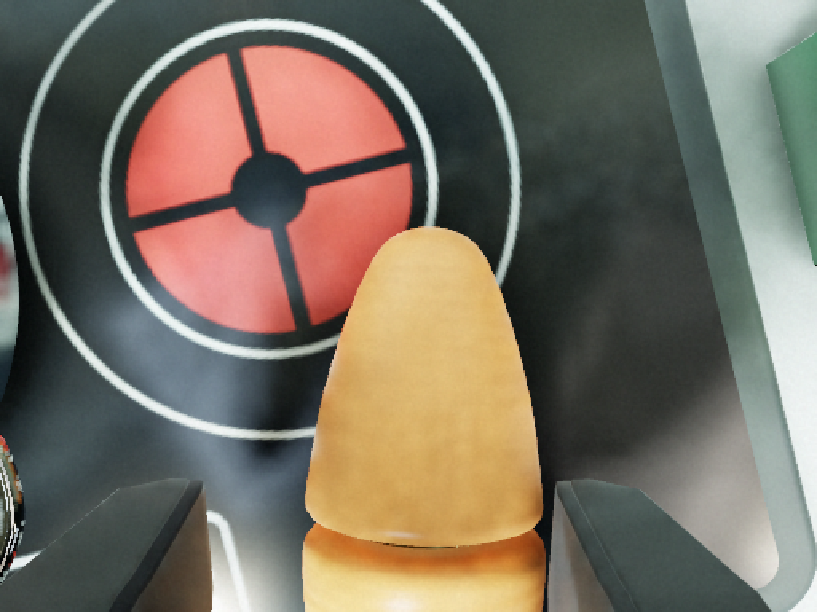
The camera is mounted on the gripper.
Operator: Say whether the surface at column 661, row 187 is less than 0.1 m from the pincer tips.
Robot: Yes
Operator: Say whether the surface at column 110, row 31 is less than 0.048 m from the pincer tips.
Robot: No
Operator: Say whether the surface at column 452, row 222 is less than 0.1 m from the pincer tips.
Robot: Yes
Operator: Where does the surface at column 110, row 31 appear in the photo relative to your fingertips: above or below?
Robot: Above
